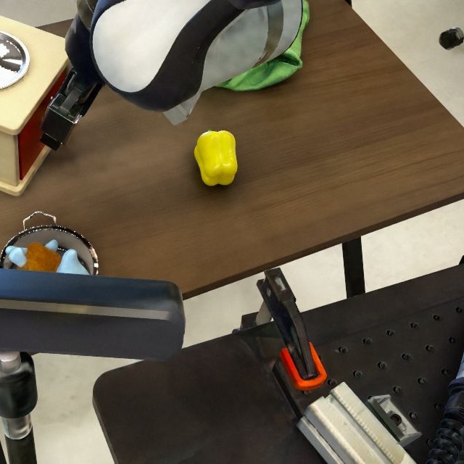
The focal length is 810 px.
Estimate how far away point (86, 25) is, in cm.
72.3
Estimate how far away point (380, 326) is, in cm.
73.7
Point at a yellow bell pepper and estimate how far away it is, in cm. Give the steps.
Position in the image: (213, 156)
Edge pixels: (214, 131), (217, 183)
Size in pixels = √((217 - 214)² + (183 - 131)²) = 52 px
Physical size ≈ 6.0 cm
Distance from the camera = focal length × physical size / size in pixels = 810 × 6.0 / 52 = 93.5 cm
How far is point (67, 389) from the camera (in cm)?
153.0
